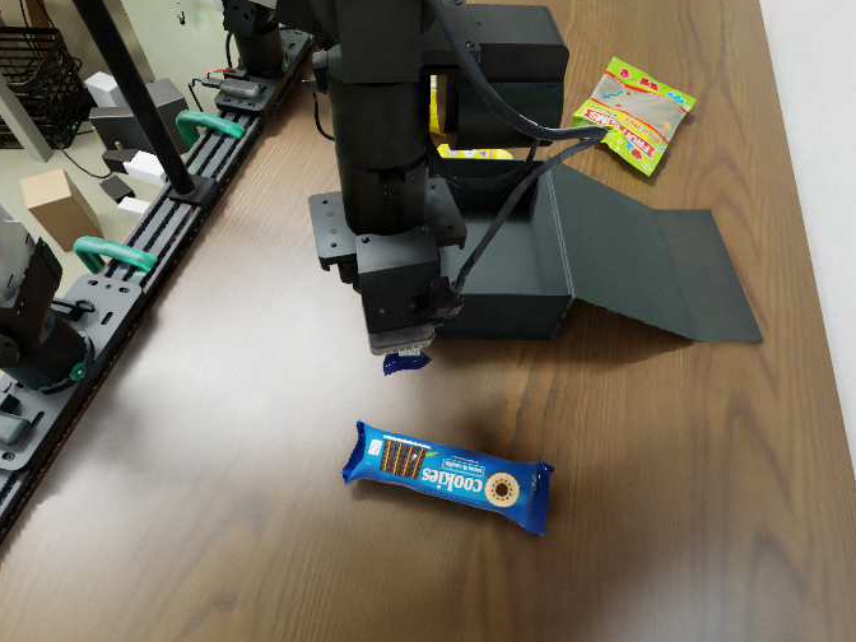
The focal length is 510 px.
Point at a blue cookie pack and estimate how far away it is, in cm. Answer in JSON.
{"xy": [428, 459], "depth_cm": 44.1}
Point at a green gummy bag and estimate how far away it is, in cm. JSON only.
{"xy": [629, 116], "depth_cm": 71.8}
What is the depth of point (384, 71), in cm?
23.5
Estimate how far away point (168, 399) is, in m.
0.50
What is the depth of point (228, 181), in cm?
64.9
